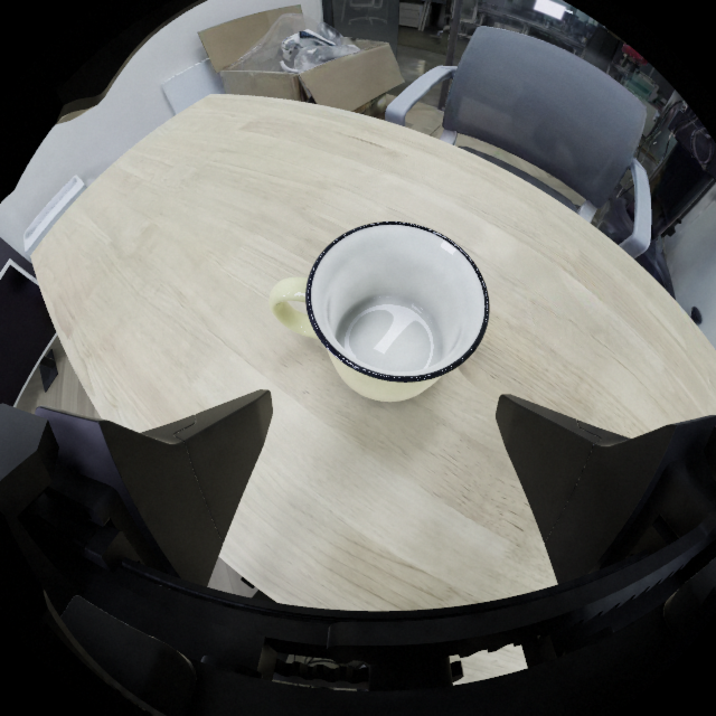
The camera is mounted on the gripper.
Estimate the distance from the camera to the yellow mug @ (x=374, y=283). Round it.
Looks like 21 cm.
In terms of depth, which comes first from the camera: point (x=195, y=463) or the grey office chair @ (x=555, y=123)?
The closer one is point (x=195, y=463).
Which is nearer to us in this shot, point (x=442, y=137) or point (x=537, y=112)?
Looks like point (x=537, y=112).
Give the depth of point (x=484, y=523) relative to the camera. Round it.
Around 19 cm.
